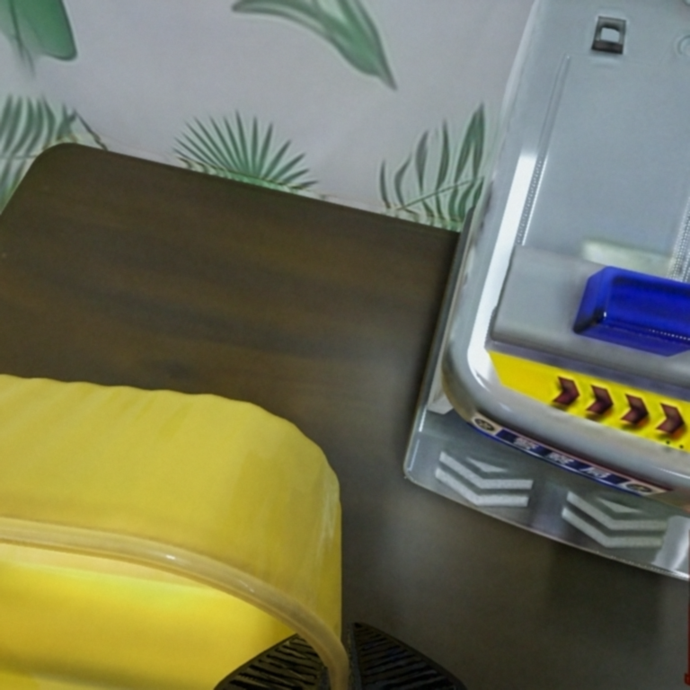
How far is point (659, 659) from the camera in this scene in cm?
21.1

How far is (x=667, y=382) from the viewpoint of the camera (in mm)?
124

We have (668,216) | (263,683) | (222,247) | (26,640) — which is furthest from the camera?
(222,247)

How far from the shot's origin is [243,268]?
11.53 inches

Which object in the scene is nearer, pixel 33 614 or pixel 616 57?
pixel 616 57

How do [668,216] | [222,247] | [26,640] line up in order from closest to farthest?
1. [668,216]
2. [26,640]
3. [222,247]

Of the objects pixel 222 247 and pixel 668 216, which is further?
pixel 222 247

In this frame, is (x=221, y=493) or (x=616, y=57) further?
(x=616, y=57)

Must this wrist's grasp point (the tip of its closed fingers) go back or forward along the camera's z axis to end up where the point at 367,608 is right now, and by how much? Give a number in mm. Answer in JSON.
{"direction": "forward", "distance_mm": 85}

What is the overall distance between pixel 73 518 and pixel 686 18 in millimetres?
220

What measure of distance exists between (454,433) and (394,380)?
51mm

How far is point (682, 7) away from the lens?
4.98 inches

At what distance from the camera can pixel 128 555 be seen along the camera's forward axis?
0.284 ft

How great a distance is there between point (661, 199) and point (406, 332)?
16.1 cm

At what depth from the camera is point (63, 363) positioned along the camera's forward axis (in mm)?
281

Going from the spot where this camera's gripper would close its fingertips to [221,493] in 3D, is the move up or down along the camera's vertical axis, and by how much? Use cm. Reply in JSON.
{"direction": "up", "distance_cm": 6.2}

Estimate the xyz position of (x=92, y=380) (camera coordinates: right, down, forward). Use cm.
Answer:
(-17.0, 2.4, 27.6)

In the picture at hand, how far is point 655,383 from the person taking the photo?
0.125 metres

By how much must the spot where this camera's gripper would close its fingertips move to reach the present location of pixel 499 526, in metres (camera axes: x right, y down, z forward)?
(0.089, 0.004, 0.092)

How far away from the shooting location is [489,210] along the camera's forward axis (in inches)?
5.26

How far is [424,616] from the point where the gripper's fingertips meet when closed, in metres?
0.105

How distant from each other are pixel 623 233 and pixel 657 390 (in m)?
0.048

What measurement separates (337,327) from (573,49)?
0.184 meters

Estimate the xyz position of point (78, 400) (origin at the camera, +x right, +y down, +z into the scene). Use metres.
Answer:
(-0.086, 0.018, 0.133)

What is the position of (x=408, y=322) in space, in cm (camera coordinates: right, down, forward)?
(4.2, -1.5, 27.3)

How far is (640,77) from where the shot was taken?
0.125m

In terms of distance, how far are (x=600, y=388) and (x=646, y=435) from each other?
0.058ft
